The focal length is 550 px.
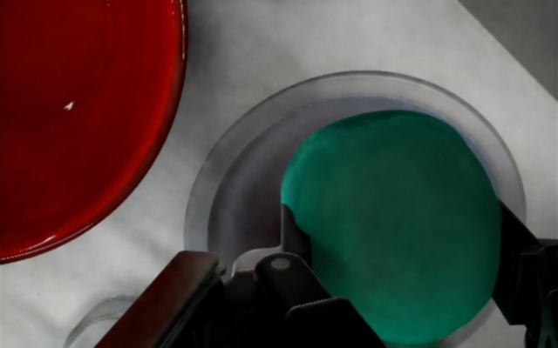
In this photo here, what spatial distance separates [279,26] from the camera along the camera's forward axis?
234mm

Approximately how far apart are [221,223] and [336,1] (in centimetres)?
12.6

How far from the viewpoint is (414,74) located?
0.792ft

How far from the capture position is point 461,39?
0.778ft

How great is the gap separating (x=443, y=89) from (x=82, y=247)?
0.184 metres

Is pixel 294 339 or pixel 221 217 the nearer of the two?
pixel 294 339

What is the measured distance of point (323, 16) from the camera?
0.764 ft

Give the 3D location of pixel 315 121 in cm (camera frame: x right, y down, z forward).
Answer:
(1.9, -2.8, 29.2)

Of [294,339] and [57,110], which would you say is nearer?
[294,339]

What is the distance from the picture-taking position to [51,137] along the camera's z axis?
21.2 centimetres

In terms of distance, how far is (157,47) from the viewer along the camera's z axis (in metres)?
0.179

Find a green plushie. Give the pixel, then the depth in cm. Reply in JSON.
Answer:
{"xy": [381, 204], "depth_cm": 13.0}

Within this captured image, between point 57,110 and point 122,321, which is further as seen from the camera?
point 57,110

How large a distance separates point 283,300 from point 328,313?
14 mm

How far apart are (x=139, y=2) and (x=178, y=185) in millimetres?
93

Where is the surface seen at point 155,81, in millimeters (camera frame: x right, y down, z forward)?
(-40, -30, 178)

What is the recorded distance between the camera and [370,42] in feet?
0.777

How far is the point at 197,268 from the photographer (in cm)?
11.3
